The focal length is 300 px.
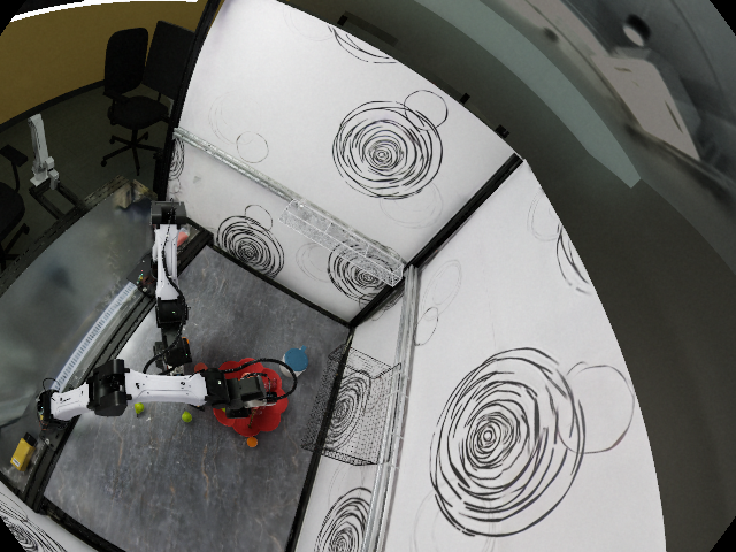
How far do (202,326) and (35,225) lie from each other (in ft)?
6.03

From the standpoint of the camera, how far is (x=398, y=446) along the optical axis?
591 mm

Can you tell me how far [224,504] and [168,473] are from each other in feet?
0.60

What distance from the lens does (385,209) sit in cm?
96.7

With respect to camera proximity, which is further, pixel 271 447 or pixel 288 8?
pixel 271 447

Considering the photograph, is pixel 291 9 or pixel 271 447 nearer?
pixel 291 9

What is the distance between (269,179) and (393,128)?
0.45 meters

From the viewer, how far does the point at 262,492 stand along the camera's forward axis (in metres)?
0.70

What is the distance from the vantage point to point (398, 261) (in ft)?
3.43

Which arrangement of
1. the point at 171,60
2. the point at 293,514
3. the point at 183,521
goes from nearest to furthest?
the point at 183,521
the point at 293,514
the point at 171,60

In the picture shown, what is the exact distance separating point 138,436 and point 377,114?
114.6cm

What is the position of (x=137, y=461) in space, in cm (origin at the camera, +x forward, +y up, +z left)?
(55.2, -51.4, 63.8)

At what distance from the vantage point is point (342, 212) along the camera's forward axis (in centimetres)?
100.3

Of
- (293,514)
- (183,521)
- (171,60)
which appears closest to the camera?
(183,521)

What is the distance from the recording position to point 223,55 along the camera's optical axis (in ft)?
2.24

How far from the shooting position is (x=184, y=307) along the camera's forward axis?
0.64m

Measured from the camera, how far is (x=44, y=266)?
62.7cm

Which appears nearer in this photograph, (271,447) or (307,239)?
(271,447)

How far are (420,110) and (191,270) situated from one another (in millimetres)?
963

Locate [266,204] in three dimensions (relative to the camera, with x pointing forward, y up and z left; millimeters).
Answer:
(1033, 260, 368)

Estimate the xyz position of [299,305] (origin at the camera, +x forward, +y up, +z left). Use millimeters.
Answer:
(1212, -120, 280)

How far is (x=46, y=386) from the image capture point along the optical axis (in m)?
0.47

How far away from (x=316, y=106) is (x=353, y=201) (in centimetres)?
33.2
